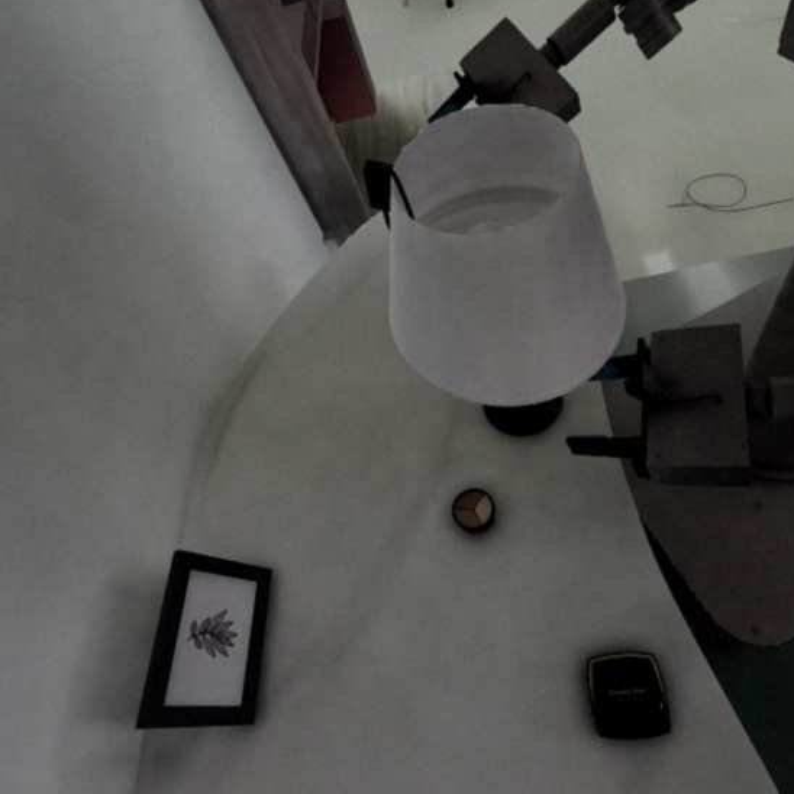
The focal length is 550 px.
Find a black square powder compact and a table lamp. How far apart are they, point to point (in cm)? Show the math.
Black square powder compact: pixel (622, 690), depth ≈ 50.3 cm
Table lamp: pixel (467, 338), depth ≈ 43.7 cm
Difference across the image ≈ 34.8 cm
Depth difference = 50.3 - 43.7 = 6.6 cm
Total distance = √(difference across the image² + depth difference²) = √(34.8² + 6.6²) = 35.4 cm
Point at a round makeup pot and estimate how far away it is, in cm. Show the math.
Pixel: (478, 507)
Opposite edges: (474, 488), (474, 534)
Span in pixels = 534 - 488 = 46 px
Actual span ≈ 5.2 cm
Distance from the camera = focal length · actual span / span in pixels = 550 · 5.2 / 46 = 62.2 cm
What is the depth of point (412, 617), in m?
0.593
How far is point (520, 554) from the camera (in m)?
0.608
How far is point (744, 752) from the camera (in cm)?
48.2
